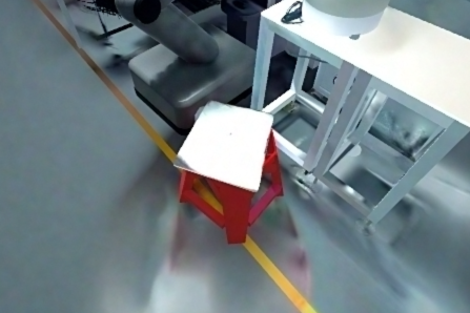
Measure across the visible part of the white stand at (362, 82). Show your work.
True size ≈ 70.7 cm
Endpoints: (269, 7), (447, 152)
Apparent size = sqrt((447 - 269)^2 + (152 - 7)^2) = 230 px
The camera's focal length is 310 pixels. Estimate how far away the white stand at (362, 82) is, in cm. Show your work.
Distance from the camera = focal length * true size / apparent size = 310 * 70.7 / 230 = 95.3 cm
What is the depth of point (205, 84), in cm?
149.3
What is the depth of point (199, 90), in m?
1.468
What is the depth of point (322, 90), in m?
1.738
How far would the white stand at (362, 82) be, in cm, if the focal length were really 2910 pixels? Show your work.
Distance from the camera = focal length * true size / apparent size = 2910 * 70.7 / 230 = 894.5 cm
